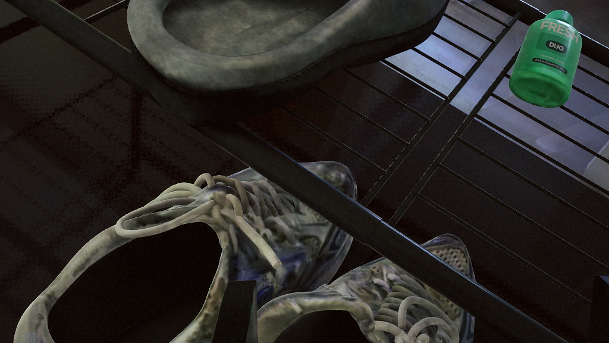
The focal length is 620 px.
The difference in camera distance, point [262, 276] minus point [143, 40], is 55 millimetres.
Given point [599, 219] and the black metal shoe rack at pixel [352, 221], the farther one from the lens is point [599, 219].
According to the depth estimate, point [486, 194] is 343 millimetres from the camera.
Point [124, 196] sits 459 millimetres from the camera.
